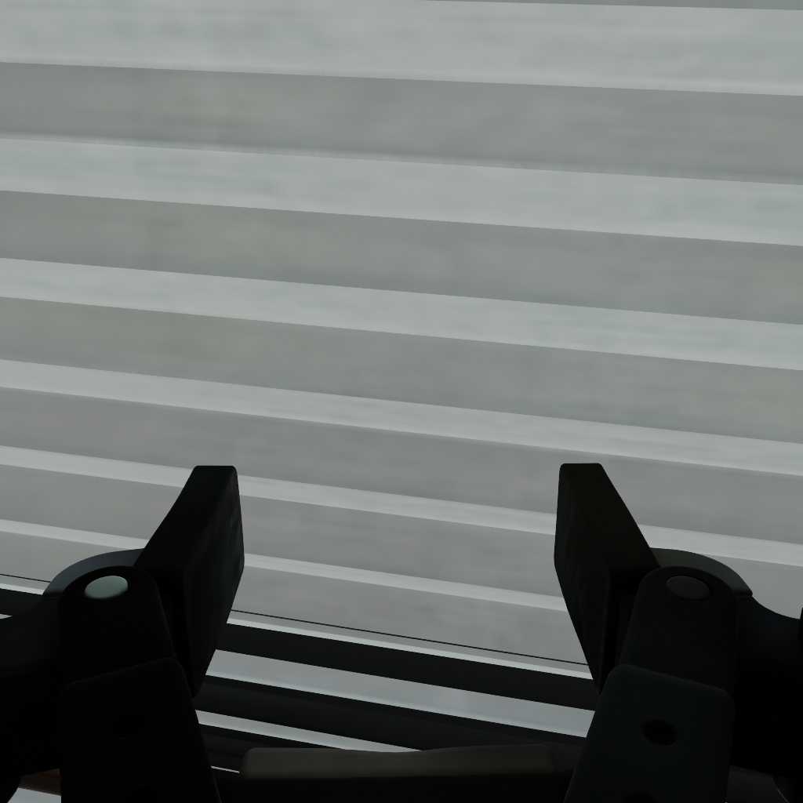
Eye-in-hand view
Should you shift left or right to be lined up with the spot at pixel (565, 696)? right
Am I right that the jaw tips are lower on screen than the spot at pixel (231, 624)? no
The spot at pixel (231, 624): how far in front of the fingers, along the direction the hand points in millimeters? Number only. 124
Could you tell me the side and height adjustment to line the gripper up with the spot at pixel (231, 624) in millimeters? left: 66, then down: 116
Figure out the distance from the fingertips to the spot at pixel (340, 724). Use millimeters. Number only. 199
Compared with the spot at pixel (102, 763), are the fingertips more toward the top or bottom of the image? top
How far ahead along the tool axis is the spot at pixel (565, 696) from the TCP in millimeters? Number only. 97
